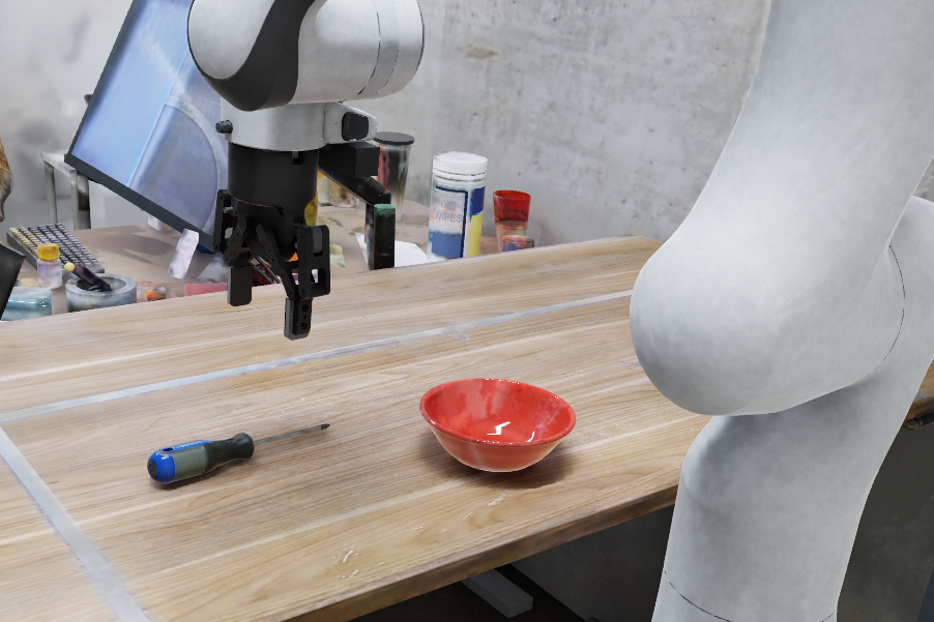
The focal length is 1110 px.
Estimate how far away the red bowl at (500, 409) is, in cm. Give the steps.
Physical span ≈ 15.2 cm
Edge pixels: (427, 424), (575, 424)
Span in the image = 575 - 427 = 148 px
Distance = focal length · physical span / span in the image = 1110 · 15.2 / 148 = 114.0 cm
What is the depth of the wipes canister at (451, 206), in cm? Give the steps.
Physical span ≈ 10.3 cm
Edge pixels: (431, 205), (483, 209)
Span in the image = √((483 - 431)² + (209 - 205)²) = 52 px
Distance = focal length · physical span / span in the image = 1110 · 10.3 / 52 = 219.9 cm
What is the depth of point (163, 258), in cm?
207.9
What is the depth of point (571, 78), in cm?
218.1
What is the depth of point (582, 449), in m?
1.215
